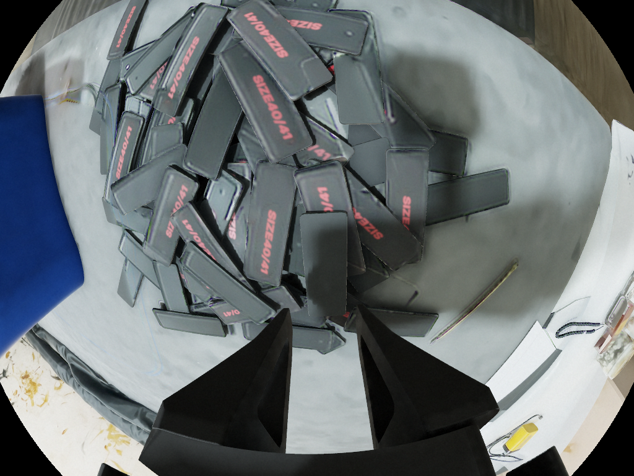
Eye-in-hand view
1. Tell me the distance from the viewpoint to the black label seen at column 327, row 292. In centimetres, please. Use a full sentence.
Seen from the camera, the black label seen at column 327, row 292 lies at a depth of 13.6 centimeters.
2. Camera-to-pixel column 503, row 365 range, in centimetres? Use a full sentence.
The distance from the camera to pixel column 503, row 365 is 17.4 centimeters.
3. Depth to pixel column 98, row 143, please. In centimetres, please. Use a full sentence.
As far as I can tell, pixel column 98, row 143 is 12.4 centimeters from the camera.
4. From where this photo was taken, how far away is pixel column 505, row 329, in centimetres? Use a full sentence.
The z-distance from the camera to pixel column 505, row 329 is 15.8 centimeters.
5. the depth at pixel column 332, row 205, in centimetres? Use a full sentence.
Looking through the camera, pixel column 332, row 205 is about 11.7 centimeters away.
